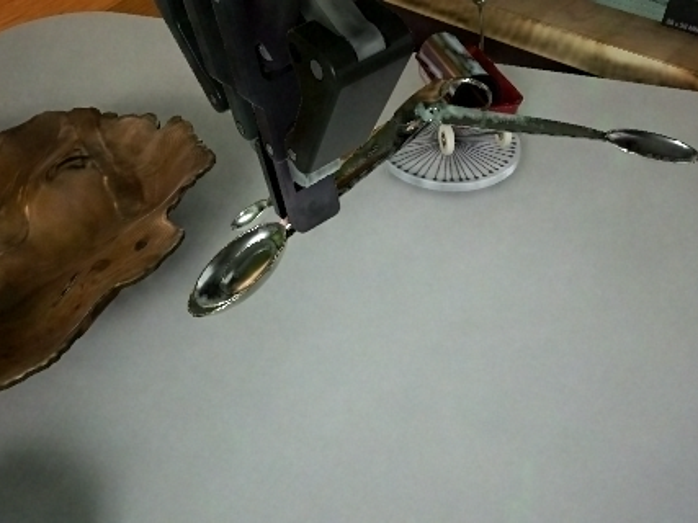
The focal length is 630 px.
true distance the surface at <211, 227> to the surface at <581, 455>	0.252 m.
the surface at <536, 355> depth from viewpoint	0.327 m.
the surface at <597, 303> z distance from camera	0.352 m.
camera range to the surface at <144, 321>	0.350 m.
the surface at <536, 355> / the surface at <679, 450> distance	0.076 m.
